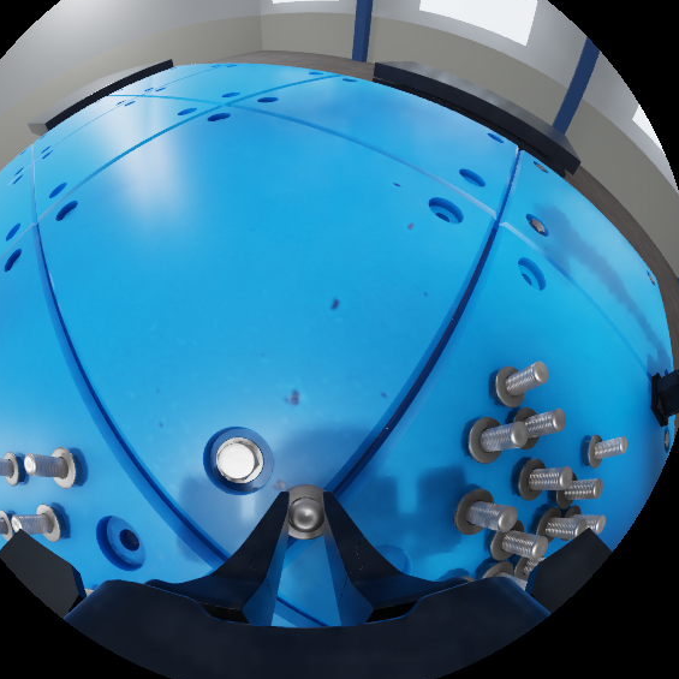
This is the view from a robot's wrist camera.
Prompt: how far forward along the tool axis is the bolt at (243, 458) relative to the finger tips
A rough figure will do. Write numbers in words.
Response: Four centimetres.

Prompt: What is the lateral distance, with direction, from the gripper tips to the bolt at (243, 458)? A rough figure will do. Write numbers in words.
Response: Left by four centimetres.

